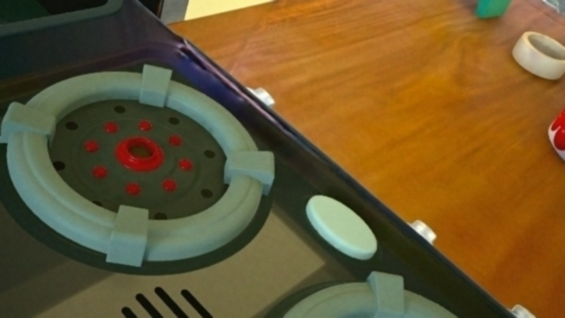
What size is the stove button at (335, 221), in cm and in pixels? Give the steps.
Real size ≈ 2.9 cm
Edges: (311, 197), (371, 257)
Size in pixels = √((371 − 311)² + (257 − 197)²) = 85 px
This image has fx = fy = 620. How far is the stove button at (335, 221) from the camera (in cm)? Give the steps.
Depth = focal length × real size ÷ size in pixels = 620 × 2.9 ÷ 85 = 21.2 cm
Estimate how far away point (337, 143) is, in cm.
31.8
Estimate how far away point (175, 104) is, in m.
0.229
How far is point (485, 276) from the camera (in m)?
0.280
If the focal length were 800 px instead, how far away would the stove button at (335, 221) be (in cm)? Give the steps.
Depth = focal length × real size ÷ size in pixels = 800 × 2.9 ÷ 85 = 27.3 cm
